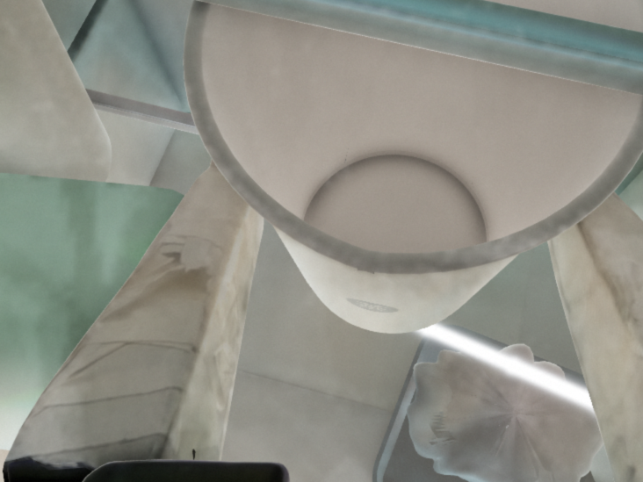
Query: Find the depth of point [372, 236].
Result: approximately 0.16 m
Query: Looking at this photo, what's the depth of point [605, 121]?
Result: approximately 0.09 m
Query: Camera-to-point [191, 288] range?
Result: approximately 0.09 m
